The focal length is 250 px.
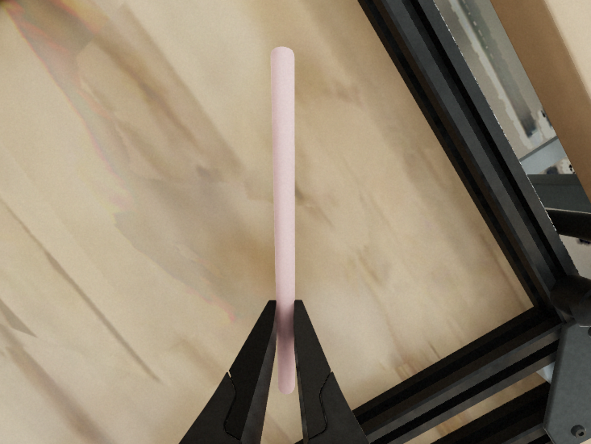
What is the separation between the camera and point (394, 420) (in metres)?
0.151

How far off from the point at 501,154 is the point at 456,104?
35 millimetres

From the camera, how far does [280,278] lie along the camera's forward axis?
10.3cm

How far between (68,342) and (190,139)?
0.160m

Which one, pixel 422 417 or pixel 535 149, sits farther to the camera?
pixel 535 149

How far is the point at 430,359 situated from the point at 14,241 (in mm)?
278

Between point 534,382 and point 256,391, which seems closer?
point 256,391

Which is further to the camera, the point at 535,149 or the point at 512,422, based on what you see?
the point at 535,149

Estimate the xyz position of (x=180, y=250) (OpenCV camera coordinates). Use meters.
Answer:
(-0.072, 0.018, 0.157)

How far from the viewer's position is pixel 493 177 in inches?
4.88

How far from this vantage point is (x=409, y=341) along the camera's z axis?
16.3 centimetres

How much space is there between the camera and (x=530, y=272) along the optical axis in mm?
137

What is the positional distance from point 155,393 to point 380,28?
26.5 centimetres

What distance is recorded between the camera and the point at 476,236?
5.89 inches

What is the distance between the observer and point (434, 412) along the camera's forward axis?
0.152 m

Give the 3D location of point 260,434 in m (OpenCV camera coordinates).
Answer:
(-0.012, 0.075, 0.089)

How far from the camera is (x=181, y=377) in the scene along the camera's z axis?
0.173 meters
